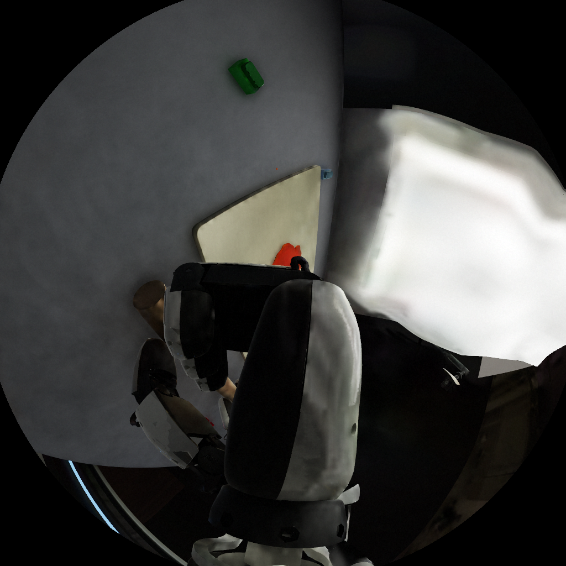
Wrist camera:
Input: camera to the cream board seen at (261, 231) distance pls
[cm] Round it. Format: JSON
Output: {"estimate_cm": 22}
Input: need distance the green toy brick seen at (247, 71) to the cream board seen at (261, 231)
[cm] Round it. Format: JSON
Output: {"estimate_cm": 16}
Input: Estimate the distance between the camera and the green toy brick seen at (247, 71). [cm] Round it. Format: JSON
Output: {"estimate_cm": 10}
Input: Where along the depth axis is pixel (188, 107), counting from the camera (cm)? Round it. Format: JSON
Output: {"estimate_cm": 10}
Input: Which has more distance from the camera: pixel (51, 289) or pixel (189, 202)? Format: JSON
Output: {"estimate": "pixel (189, 202)"}
